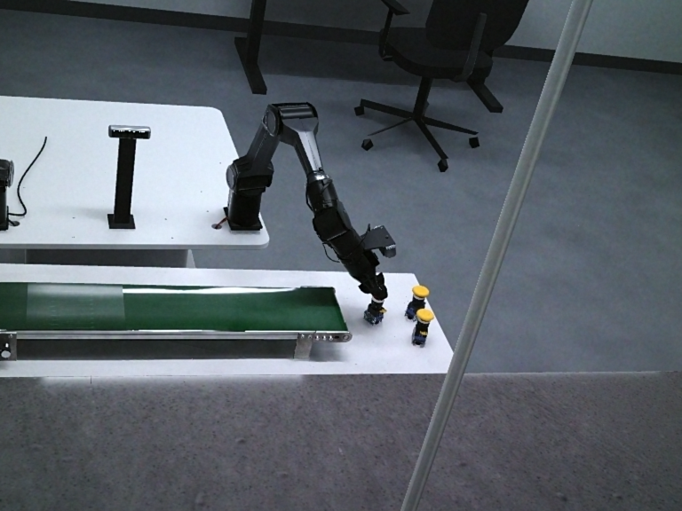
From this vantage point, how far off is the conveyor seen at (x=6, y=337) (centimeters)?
171cm
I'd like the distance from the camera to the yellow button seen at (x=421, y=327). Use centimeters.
200cm
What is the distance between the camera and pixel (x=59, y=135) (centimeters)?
248cm
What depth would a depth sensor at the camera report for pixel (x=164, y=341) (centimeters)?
187cm
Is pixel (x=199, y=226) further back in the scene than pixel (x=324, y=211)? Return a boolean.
True
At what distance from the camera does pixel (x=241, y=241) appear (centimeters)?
222cm
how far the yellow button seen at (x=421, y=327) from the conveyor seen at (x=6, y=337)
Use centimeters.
82cm
